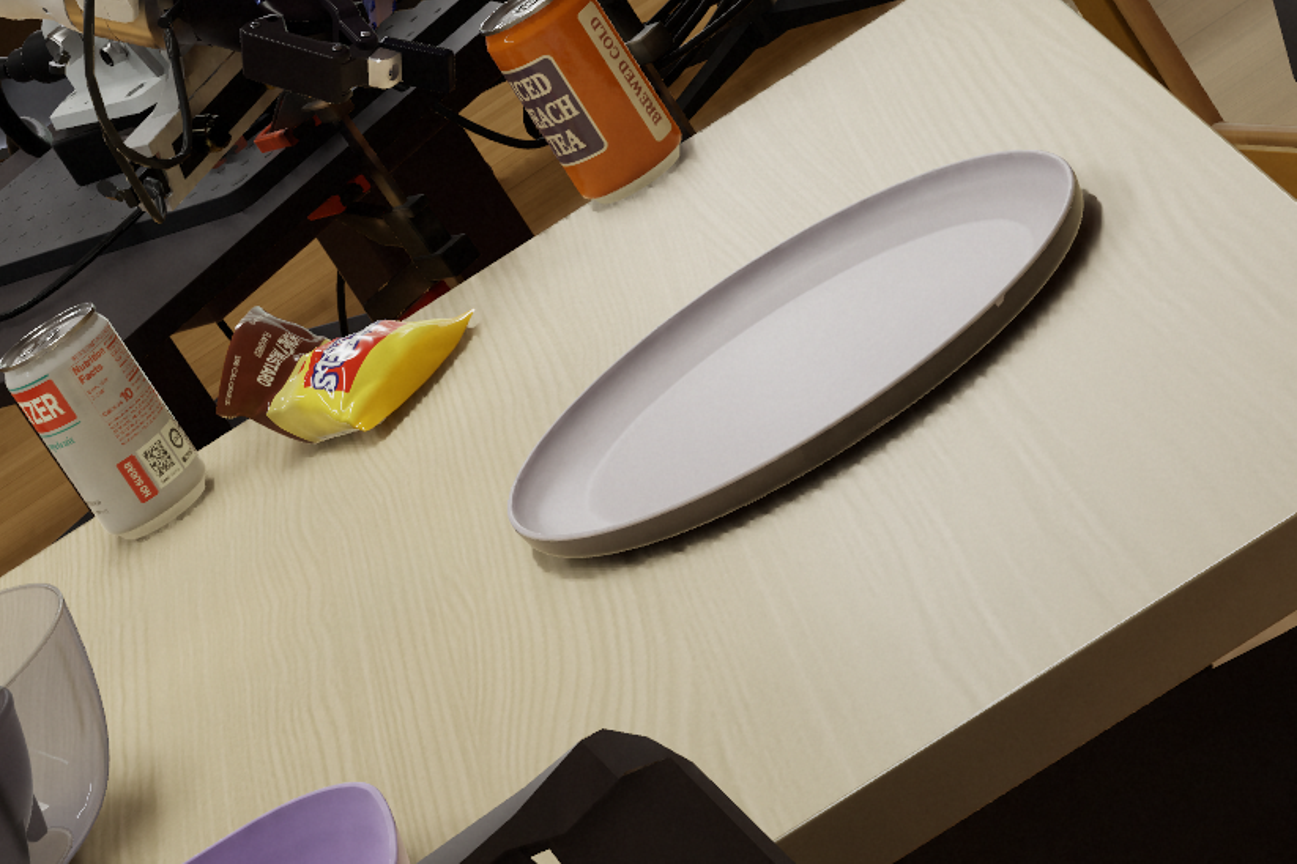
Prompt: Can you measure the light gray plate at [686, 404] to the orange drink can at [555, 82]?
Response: approx. 0.39 m

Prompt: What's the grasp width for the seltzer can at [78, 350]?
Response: approx. 0.06 m

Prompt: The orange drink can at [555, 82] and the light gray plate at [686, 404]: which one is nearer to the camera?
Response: the light gray plate

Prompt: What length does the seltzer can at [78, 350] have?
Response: approx. 0.12 m

